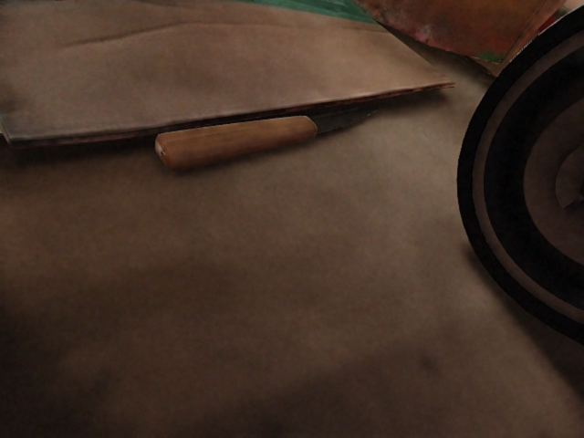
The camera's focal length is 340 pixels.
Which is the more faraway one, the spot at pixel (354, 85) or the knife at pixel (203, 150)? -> Probably the spot at pixel (354, 85).
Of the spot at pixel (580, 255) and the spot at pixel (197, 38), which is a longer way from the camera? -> That's the spot at pixel (197, 38).
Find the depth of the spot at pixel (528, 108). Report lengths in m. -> I'd say 0.204 m.
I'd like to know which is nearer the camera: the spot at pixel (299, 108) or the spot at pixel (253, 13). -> I'd say the spot at pixel (299, 108).
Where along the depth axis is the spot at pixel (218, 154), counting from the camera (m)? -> 0.208 m, roughly.
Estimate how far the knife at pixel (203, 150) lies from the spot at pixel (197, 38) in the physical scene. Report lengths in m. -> The distance is about 0.118 m.
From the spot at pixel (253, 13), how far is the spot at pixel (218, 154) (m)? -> I get 0.180 m.
